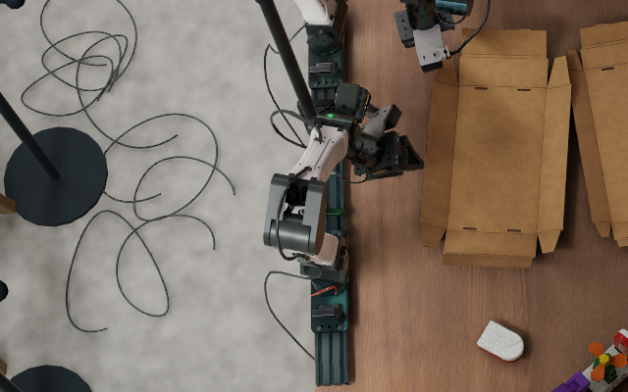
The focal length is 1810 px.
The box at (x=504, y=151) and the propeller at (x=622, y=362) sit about 0.51 meters from each other.
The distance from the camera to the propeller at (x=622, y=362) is 3.18 meters.
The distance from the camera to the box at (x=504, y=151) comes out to 3.47 meters.
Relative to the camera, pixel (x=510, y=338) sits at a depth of 3.30 meters.
